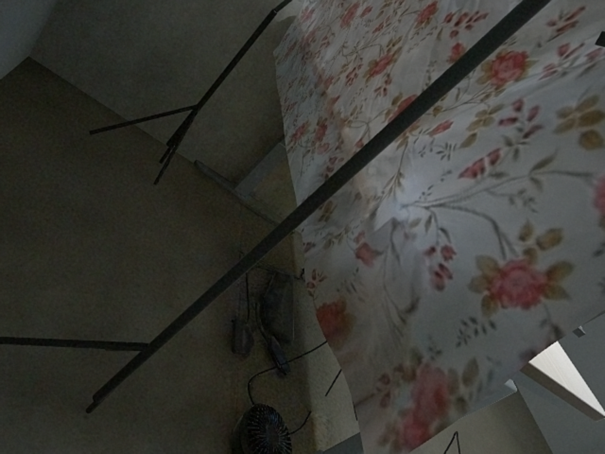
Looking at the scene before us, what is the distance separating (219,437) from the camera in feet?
3.954

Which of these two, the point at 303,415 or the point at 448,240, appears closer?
the point at 448,240

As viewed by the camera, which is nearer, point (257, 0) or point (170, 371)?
point (170, 371)

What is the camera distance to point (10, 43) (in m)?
1.330

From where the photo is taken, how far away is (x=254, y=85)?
6.083ft

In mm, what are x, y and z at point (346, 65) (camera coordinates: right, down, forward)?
(109, -398, 1017)

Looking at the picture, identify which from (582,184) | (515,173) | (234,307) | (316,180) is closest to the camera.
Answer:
(582,184)

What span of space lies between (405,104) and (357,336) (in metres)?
0.426

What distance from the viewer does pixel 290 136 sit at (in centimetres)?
109.4

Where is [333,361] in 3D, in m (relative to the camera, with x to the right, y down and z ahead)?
(0.138, 0.603, 1.845)

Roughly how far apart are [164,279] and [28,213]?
45.6 centimetres

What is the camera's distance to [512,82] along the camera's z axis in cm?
57.0

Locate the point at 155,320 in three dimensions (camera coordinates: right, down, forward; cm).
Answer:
(-46.5, 29.5, 130.5)

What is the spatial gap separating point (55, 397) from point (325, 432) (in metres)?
0.944

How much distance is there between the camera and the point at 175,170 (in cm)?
191.0

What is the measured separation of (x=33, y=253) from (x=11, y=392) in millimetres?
396

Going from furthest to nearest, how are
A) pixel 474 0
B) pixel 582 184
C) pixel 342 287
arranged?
pixel 474 0
pixel 342 287
pixel 582 184

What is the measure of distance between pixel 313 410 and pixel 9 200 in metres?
1.232

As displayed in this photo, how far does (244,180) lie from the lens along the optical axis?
2.093m

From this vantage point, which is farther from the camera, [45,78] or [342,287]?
[45,78]

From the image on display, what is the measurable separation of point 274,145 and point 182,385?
1.180 meters

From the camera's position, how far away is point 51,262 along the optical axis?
3.856 ft

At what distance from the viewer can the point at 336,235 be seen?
699mm
